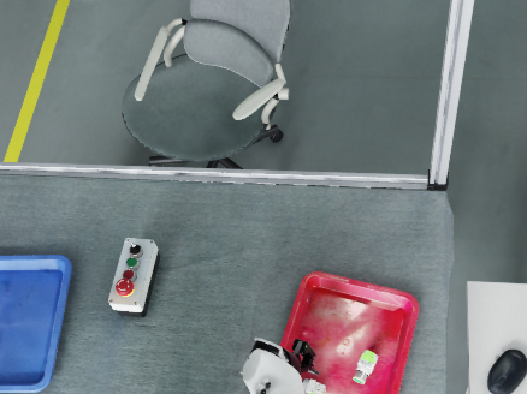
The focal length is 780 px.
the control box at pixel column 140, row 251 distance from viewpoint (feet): 5.5
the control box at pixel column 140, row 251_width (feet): 0.3
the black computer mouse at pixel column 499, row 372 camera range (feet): 5.4
